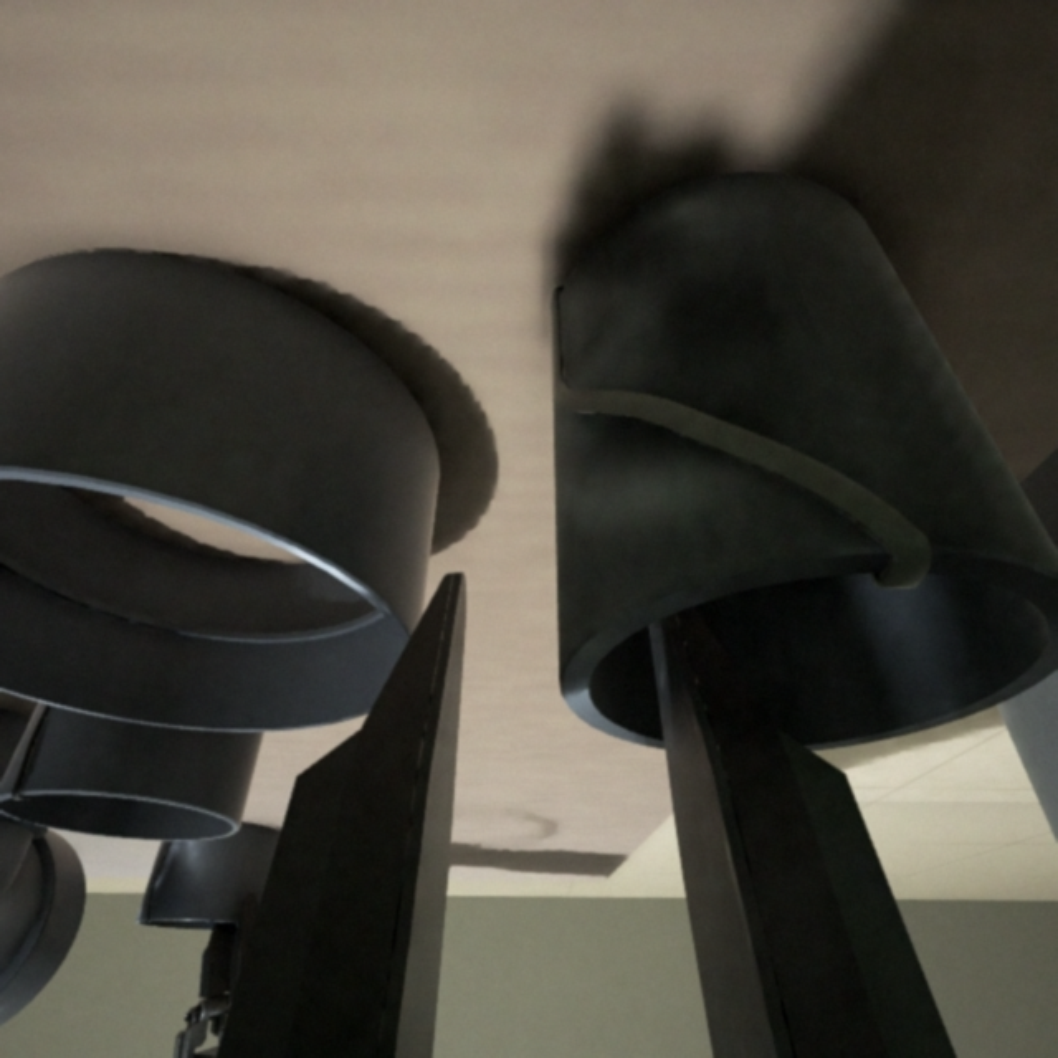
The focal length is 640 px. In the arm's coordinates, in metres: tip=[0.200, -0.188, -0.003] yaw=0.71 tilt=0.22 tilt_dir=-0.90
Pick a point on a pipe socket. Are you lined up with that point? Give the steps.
Pipe socket: pixel (878, 600)
Spot straight below the gripper: (551, 338)
Gap right in the image ≈ 0.053 m
Gap up in the image ≈ -0.013 m
Image right, in the arm's axes = (cos(yaw), sin(yaw)) = (cos(0.71), sin(0.71)) = (0.758, 0.652)
Image up, in the arm's axes = (-sin(yaw), cos(yaw)) = (-0.652, 0.758)
Move = gap right · image right + gap up · image up = 0.053 · (0.758, 0.652) + (-0.013) · (-0.652, 0.758) = (0.049, 0.025) m
New position = tip + move = (0.200, -0.188) + (0.049, 0.025) = (0.249, -0.163) m
Length of the move = √(0.049² + 0.025²) = 0.055 m
Lined up (within 0.02 m)? 0.055 ≥ 0.02, so no
